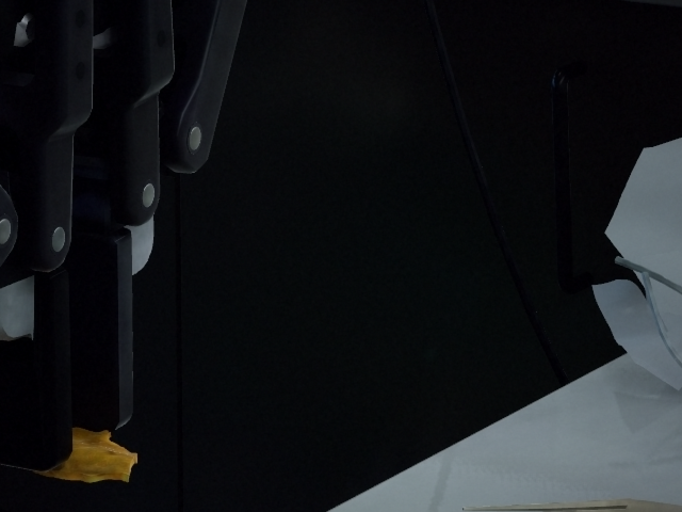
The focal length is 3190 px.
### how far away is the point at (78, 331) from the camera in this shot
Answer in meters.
0.59 metres

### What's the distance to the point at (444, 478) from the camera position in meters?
0.97 metres

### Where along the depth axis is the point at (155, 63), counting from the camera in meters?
0.57 metres

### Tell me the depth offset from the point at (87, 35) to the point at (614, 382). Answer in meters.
0.51 metres

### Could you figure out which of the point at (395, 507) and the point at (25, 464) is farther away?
The point at (395, 507)

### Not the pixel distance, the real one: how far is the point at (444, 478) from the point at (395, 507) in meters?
0.03 metres

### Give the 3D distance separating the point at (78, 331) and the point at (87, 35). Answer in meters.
0.07 metres

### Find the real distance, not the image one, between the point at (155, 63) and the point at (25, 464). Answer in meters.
0.08 metres

